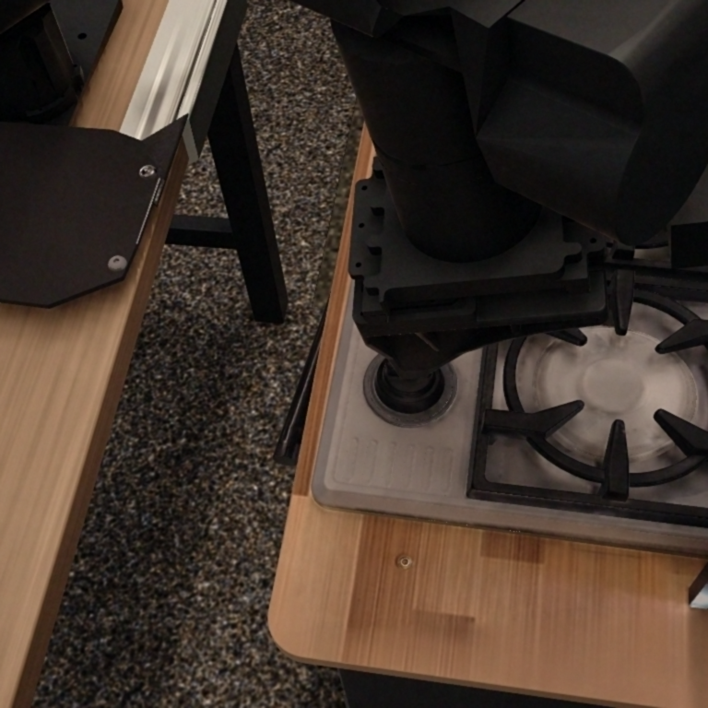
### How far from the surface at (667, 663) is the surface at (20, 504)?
A straight line from the surface at (20, 504) to the surface at (667, 663) would be 32.4 cm long.

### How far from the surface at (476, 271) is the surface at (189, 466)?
A straight line from the surface at (189, 466) to the surface at (476, 271) would be 77.7 cm long.

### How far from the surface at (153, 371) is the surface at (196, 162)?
A straight line from the surface at (196, 162) to the surface at (153, 371) would be 31.5 cm long.

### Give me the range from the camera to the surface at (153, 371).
The surface at (153, 371) is at a depth of 118.4 cm.

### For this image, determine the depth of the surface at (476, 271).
The camera depth at the surface at (476, 271) is 39.2 cm.

